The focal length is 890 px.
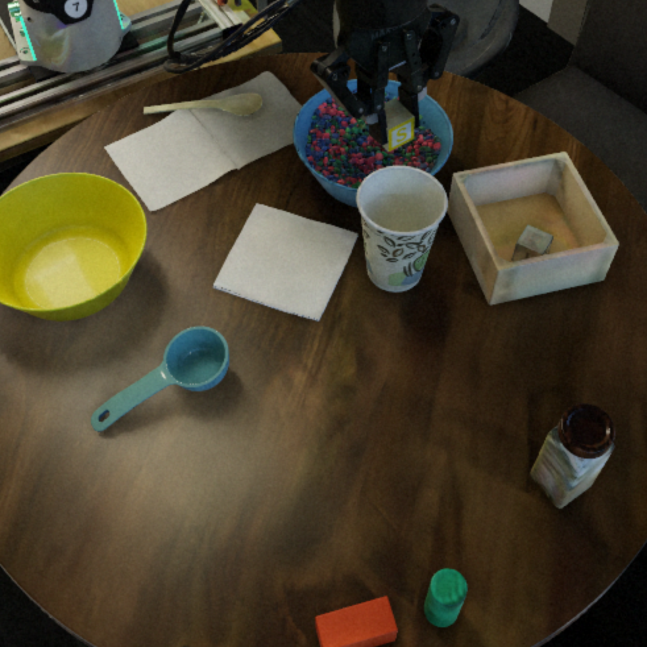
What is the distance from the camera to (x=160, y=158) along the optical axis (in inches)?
40.58

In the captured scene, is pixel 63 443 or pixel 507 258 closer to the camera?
pixel 63 443

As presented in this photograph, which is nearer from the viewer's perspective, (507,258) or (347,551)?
(347,551)

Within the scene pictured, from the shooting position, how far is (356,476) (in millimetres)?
820

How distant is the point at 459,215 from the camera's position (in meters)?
0.95

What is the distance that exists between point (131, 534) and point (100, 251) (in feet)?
1.03

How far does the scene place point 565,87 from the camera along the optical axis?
2.05m

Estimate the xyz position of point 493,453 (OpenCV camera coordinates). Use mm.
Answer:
(157, 120, 831)

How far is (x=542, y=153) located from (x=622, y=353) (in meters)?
0.28

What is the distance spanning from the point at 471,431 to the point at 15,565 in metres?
0.42

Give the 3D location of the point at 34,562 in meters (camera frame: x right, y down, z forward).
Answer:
(-0.247, 0.203, 0.779)

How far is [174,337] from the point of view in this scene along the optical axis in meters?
0.86

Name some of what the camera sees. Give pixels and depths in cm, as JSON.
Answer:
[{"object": "blue bowl", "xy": [307, 112], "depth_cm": 99.0}, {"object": "spice jar", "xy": [555, 471], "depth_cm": 76.7}, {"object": "white patterned paper cup", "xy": [389, 199], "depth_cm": 90.3}, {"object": "white paper towel", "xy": [182, 141], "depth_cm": 104.5}, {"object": "pale wooden box", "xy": [584, 236], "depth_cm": 94.4}, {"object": "yellow bowl", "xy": [21, 262], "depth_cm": 94.2}]

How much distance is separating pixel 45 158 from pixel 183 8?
398 millimetres

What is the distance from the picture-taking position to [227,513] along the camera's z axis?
2.630ft

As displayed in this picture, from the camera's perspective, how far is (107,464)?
82.7cm

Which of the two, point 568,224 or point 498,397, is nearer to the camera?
point 498,397

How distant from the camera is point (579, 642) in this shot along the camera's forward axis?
173.2 centimetres
